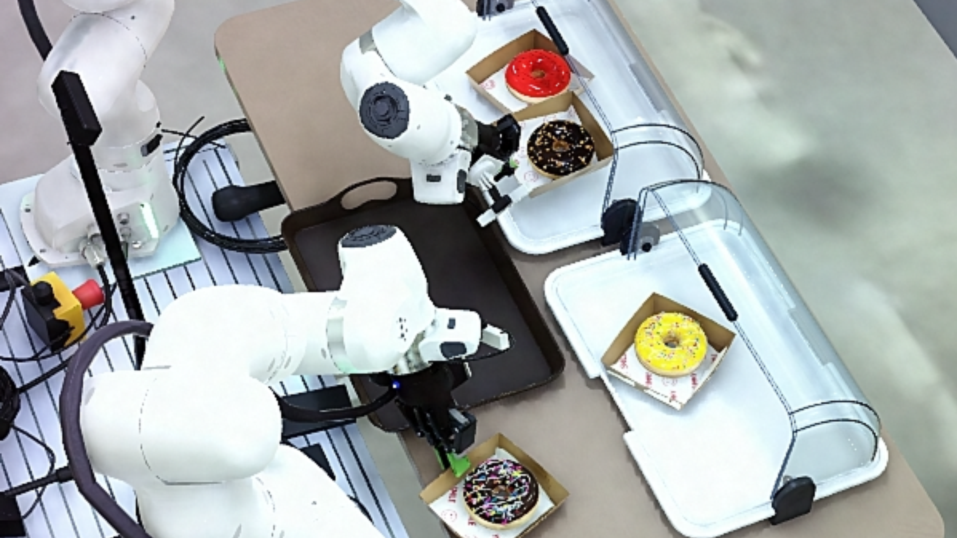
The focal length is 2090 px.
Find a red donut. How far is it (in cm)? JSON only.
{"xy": [524, 88], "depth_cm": 302.0}
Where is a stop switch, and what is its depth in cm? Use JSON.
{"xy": [55, 307], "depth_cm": 282.6}
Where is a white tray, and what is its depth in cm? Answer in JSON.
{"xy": [770, 398], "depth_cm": 276.5}
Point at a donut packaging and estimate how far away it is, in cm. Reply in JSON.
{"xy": [695, 379], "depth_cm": 276.8}
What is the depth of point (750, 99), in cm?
434.7
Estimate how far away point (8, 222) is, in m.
2.988
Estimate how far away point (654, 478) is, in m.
2.642
